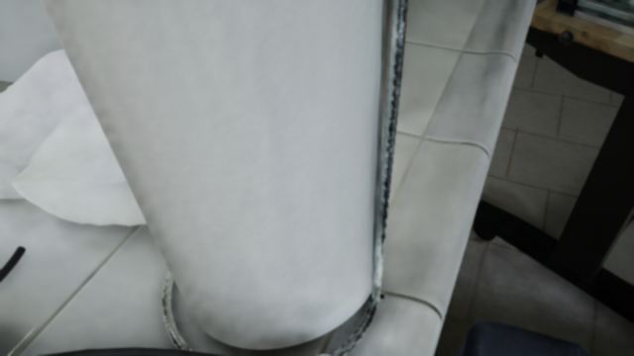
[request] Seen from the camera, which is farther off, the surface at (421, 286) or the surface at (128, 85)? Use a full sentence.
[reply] From the camera's viewpoint, the farther of the surface at (421, 286) and the surface at (128, 85) is the surface at (421, 286).
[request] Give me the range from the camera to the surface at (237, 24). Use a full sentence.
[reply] The surface at (237, 24) is at a depth of 136 mm.
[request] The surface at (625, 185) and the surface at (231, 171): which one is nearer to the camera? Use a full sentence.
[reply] Between the surface at (625, 185) and the surface at (231, 171), the one that comes first in depth is the surface at (231, 171).
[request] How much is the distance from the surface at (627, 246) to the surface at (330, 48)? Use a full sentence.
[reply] The actual distance between the surface at (627, 246) and the surface at (330, 48) is close to 1607 mm.
